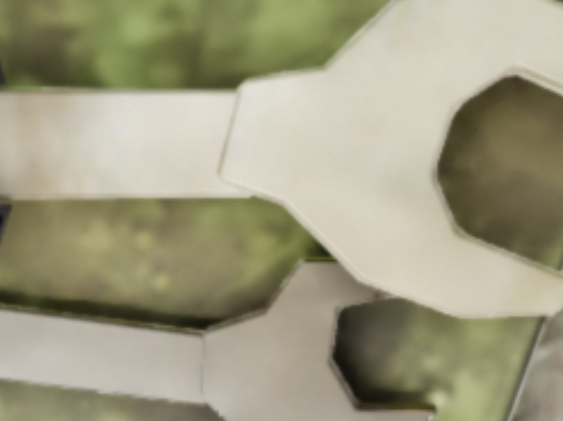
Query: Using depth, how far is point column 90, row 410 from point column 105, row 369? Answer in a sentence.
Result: The direct distance between point column 90, row 410 and point column 105, row 369 works out to 1.2 cm.
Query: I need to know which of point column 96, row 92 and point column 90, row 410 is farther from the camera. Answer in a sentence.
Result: When point column 96, row 92 and point column 90, row 410 are compared by camera distance, the farther is point column 90, row 410.
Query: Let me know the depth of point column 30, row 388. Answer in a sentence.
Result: Seen from the camera, point column 30, row 388 lies at a depth of 21.8 cm.
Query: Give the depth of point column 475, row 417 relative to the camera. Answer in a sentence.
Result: Judging by eye, point column 475, row 417 is 21.3 cm from the camera.
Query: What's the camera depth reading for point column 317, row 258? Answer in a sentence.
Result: From the lens, point column 317, row 258 is about 20.8 cm away.
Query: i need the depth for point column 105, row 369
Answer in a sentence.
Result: The picture puts point column 105, row 369 at a depth of 21.1 cm.
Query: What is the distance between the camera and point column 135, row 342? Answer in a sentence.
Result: In this image, the depth of point column 135, row 342 is roughly 21.0 cm.
